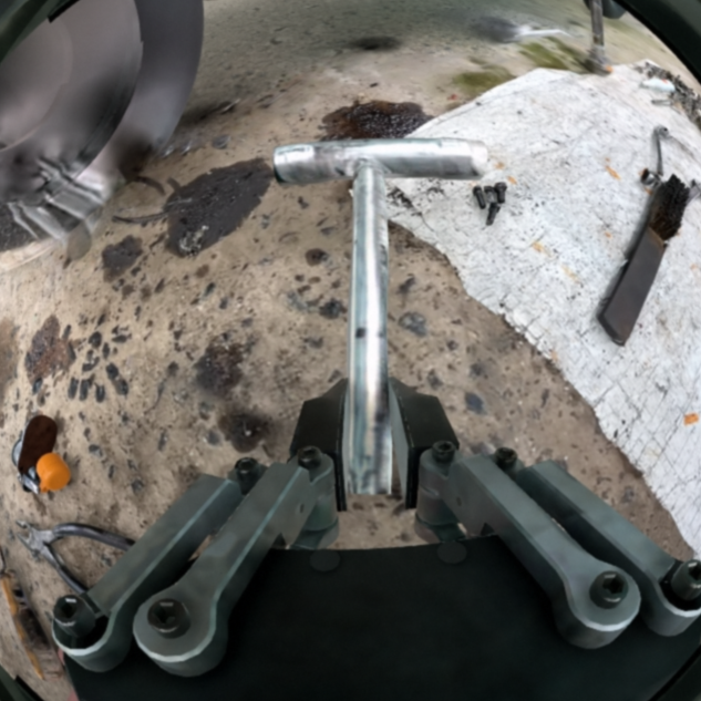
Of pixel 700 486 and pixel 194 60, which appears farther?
pixel 194 60

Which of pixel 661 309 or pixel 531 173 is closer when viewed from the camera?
pixel 661 309

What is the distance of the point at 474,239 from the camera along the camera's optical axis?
238 mm

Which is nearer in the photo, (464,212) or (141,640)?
(141,640)

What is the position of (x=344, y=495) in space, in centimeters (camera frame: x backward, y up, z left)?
(-8.3, -3.6, 0.1)

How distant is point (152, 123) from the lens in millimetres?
268

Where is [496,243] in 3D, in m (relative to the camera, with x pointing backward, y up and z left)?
(-0.236, 0.080, -0.109)

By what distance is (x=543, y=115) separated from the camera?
287 mm

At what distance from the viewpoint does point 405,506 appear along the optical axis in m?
0.08

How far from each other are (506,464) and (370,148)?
0.16 meters

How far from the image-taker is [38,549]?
176 mm

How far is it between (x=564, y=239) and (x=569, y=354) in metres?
0.10

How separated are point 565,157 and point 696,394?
252 mm

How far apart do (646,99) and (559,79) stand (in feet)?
0.65

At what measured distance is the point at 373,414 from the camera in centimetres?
12.5

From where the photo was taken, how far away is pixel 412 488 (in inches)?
3.23

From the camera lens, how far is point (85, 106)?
8.74 inches
